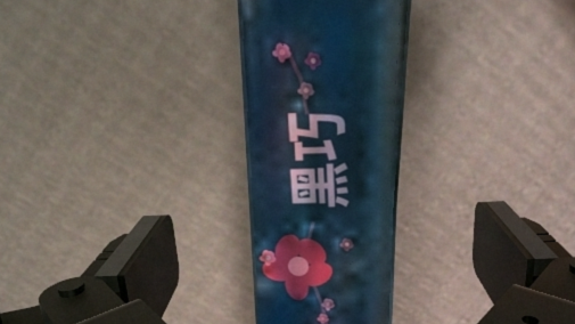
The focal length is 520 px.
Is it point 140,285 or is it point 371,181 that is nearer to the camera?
point 140,285

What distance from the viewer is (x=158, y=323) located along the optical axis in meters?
0.083

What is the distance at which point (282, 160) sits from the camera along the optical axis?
0.183 meters

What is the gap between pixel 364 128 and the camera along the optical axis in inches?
6.98

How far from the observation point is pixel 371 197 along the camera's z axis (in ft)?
0.606

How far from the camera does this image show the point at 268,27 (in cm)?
17.0

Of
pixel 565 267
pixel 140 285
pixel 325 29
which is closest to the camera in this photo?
pixel 565 267

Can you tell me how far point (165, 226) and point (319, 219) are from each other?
0.211 ft

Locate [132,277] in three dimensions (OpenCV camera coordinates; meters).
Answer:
(-0.034, 0.026, 0.117)

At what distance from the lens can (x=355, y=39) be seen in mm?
169

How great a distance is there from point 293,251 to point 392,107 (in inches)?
2.52

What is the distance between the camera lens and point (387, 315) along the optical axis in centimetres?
19.9

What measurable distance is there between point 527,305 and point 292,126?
0.364 ft

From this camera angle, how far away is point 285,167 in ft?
0.601

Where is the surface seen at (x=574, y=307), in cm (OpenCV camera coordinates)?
(4.5, 2.3, 7.8)

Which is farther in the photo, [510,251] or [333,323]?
[333,323]

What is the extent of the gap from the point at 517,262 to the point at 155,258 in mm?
87
